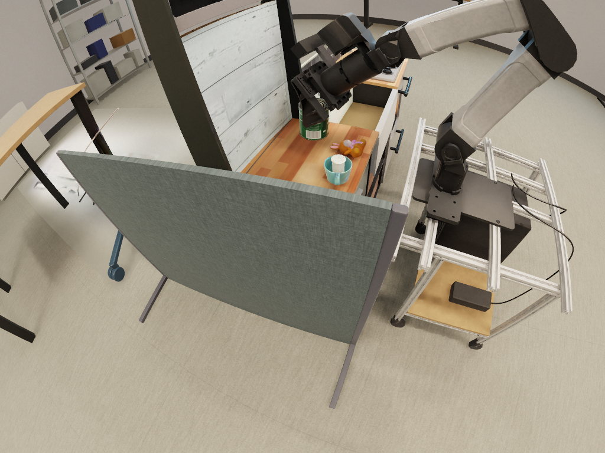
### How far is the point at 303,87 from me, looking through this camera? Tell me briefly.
About 458 mm.

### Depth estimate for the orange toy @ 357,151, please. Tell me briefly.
About 575 mm from the camera.

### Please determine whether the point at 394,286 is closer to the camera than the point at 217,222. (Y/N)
N

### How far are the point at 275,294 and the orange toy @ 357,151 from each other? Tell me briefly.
Just about 391 mm.

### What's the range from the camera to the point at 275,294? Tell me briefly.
661 mm, roughly.

